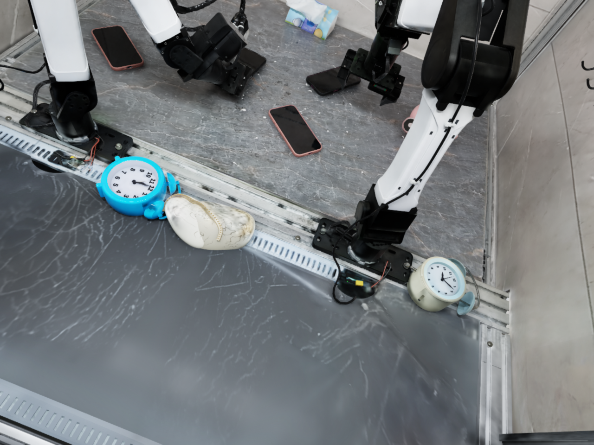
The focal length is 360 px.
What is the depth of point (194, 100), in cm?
84.4
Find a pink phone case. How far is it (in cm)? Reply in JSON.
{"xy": [281, 134], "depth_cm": 83.7}
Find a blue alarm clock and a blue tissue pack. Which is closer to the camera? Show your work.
Blue alarm clock: at (124, 183), depth ≈ 63.6 cm
Blue tissue pack: at (321, 23), depth ≈ 106.2 cm
Compare the depths: 63.6 < 106.2
Closer to the camera: blue alarm clock
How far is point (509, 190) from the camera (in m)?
0.920
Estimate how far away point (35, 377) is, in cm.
50.2
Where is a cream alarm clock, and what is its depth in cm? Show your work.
Pixel: (427, 280)
Opposite edges: (408, 281), (478, 288)
Span in pixels = √((478 - 408)² + (288 - 281)²) = 70 px
True span ≈ 13.8 cm
Distance = focal length × true span / span in pixels = 360 × 13.8 / 70 = 71.0 cm
